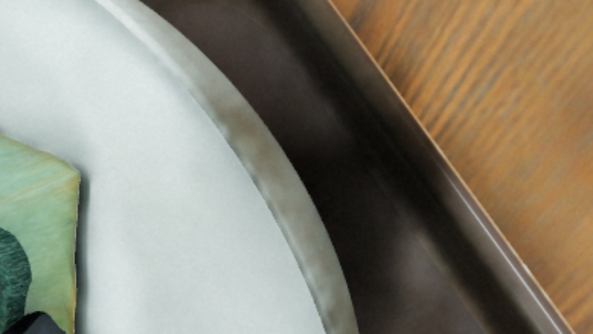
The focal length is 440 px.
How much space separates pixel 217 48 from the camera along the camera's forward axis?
0.108 metres

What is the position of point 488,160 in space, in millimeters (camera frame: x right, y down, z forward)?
(36, -1, 78)

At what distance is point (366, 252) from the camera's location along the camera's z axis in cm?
9.3

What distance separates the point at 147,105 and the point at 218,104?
0.134 feet

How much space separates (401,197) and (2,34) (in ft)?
0.346

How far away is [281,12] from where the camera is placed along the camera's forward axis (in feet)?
0.293

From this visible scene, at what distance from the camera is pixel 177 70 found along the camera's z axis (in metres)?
0.066

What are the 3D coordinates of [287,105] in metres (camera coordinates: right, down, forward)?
(-0.002, -0.013, 0.099)

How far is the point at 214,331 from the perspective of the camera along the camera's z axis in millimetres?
112

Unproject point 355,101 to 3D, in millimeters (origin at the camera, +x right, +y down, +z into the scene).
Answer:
(11, -11, 78)

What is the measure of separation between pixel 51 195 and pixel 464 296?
94 mm

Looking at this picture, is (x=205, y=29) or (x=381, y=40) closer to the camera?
(x=381, y=40)

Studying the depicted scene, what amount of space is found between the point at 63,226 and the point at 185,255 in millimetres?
31

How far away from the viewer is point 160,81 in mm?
97

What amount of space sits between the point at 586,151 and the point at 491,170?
0.052 feet

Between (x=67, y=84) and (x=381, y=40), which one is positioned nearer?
(x=381, y=40)

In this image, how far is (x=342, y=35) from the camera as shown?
7.4 centimetres

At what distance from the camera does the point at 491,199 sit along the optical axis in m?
0.079

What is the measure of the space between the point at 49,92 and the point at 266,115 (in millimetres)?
55

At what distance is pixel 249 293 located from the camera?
10.1 centimetres
